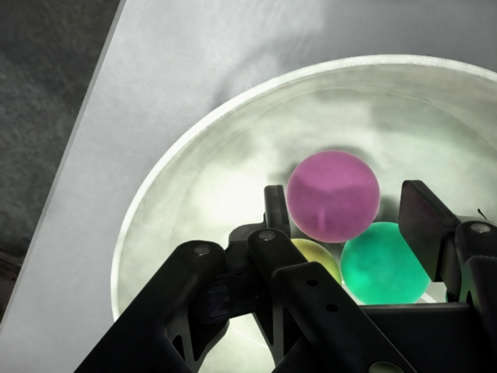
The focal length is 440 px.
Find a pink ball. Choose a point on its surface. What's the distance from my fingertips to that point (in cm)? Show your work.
Where the fingertips would meet: pixel (339, 203), depth ≈ 17.1 cm
Pink ball: pixel (337, 210), depth ≈ 16.7 cm
Forward = object depth − fingertip depth = 16.7 − 17.1 = -0.4 cm
Right of the fingertips ≈ -0.2 cm
Down from the fingertips ≈ 0.3 cm
Straight-line distance = √(forward² + right² + down²) = √((-0.4)² + (-0.2)² + 0.3²) = 0.5 cm
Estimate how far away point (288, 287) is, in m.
0.10
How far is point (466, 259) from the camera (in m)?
0.11
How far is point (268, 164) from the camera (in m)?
0.20
